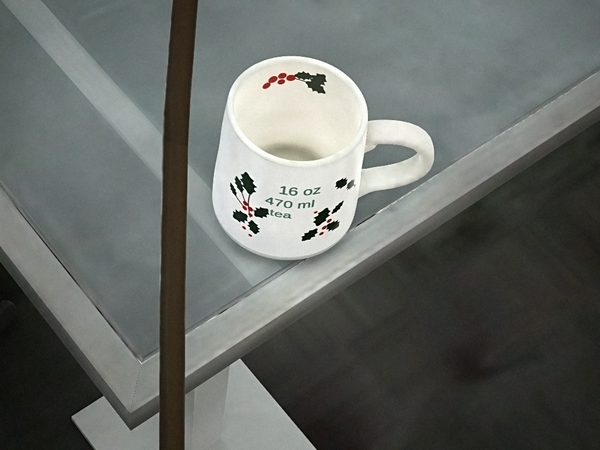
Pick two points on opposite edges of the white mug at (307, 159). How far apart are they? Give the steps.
Physical size ≈ 13.1 cm
Edge pixels: (245, 248), (359, 88)
Size in pixels = √((359 - 245)² + (248 - 88)²) = 196 px
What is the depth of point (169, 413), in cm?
20.3
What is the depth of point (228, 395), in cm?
195.8
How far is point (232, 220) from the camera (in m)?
0.823
